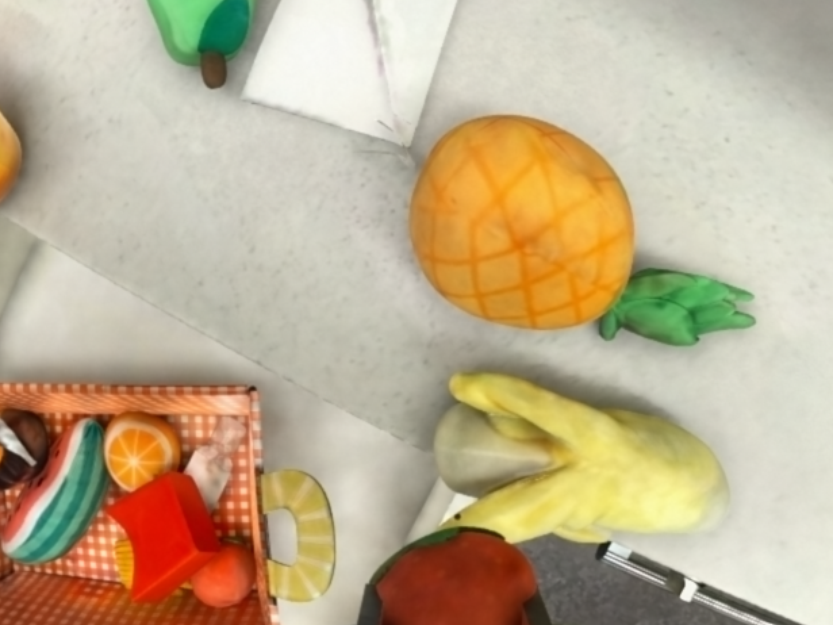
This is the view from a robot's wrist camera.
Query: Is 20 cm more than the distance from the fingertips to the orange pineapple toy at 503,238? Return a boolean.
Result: true
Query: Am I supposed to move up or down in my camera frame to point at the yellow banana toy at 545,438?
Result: up
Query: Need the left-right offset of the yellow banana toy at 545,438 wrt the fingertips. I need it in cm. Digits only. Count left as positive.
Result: -4.1
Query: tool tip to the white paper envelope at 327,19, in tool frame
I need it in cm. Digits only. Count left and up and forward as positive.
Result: [6.0, 24.2, 13.3]
